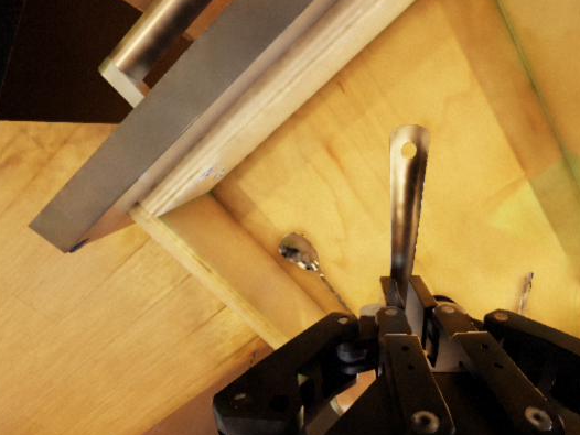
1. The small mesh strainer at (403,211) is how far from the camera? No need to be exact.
Roughly 14 cm.
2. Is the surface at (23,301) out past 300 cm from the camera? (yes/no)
no
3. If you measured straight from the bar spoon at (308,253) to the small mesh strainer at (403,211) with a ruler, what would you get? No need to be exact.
Around 15 cm, point to point.
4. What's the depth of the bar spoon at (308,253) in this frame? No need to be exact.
29 cm.
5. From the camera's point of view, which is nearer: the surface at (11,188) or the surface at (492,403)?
The surface at (492,403) is nearer the lens.
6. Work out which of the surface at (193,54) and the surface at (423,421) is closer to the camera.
The surface at (423,421), I think.
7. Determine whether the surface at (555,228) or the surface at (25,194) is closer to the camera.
Closer: the surface at (555,228)
